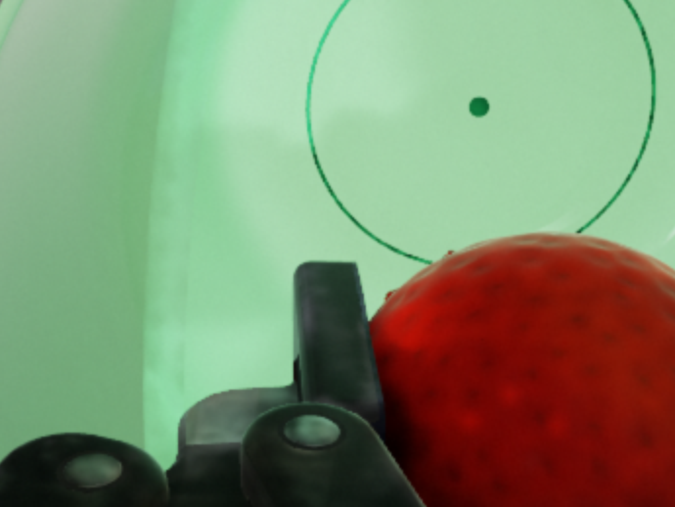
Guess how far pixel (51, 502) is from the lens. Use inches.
4.5 in

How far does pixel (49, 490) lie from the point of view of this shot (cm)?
11.6 cm

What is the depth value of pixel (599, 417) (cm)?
13.2 cm

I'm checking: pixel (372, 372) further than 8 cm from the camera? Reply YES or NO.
YES

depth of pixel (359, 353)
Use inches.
5.7 in

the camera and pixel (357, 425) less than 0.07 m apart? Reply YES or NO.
NO

